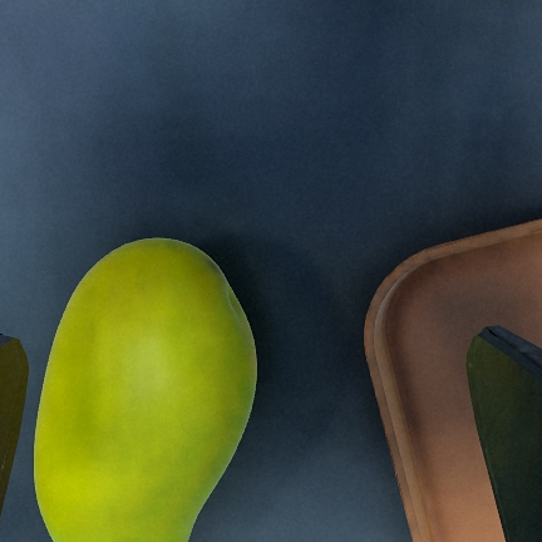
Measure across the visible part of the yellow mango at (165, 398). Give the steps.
Actual span ≈ 5.9 cm
Edges: (44, 378), (249, 413)
Span in the image = sqrt((249 - 44)^2 + (413 - 378)^2) = 208 px
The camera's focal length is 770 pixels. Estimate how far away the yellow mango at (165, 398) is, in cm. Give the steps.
Depth = focal length * actual span / span in the image = 770 * 5.9 / 208 = 21.8 cm
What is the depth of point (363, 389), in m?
0.254
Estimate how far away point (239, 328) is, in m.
0.221
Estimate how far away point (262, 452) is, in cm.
26.6
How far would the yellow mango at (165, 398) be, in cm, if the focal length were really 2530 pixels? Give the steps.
Depth = focal length * actual span / span in the image = 2530 * 5.9 / 208 = 71.8 cm
